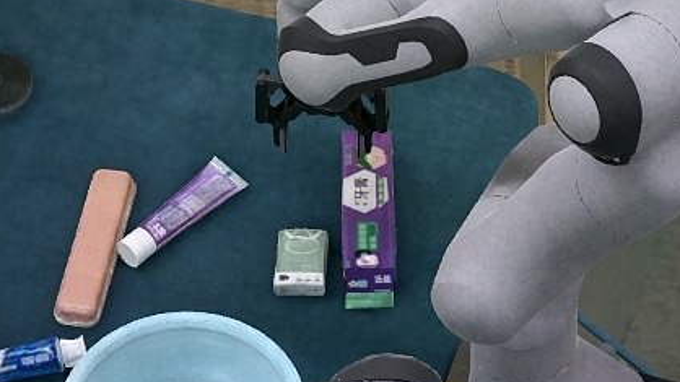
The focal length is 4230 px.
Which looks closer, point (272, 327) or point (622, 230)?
point (622, 230)

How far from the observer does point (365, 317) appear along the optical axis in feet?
15.047

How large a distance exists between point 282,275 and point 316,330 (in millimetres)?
72

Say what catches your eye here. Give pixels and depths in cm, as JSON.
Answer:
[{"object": "purple toothpaste box", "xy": [368, 221], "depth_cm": 460.8}, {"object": "purple toothpaste tube", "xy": [199, 199], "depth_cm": 466.1}, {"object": "pink toothbrush case", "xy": [93, 249], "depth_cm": 462.4}]

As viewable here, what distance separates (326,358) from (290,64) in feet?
1.569

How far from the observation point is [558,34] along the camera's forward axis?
398.4cm

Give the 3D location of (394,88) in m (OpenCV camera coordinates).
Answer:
(0.061, -0.115, 4.766)

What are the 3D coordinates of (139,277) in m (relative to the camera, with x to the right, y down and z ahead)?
(-0.220, 0.094, 4.630)

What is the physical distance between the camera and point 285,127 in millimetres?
4469

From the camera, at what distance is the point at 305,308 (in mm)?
4597

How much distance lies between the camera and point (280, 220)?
4667 millimetres

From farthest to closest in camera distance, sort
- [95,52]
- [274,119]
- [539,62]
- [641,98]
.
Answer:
[539,62] → [95,52] → [274,119] → [641,98]

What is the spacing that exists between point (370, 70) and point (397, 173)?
572 millimetres

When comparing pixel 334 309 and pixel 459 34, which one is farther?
pixel 334 309

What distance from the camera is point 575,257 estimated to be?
13.476 feet

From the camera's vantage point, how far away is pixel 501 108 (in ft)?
15.564

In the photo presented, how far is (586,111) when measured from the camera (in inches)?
153.11

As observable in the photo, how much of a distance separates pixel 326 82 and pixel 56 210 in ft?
1.991
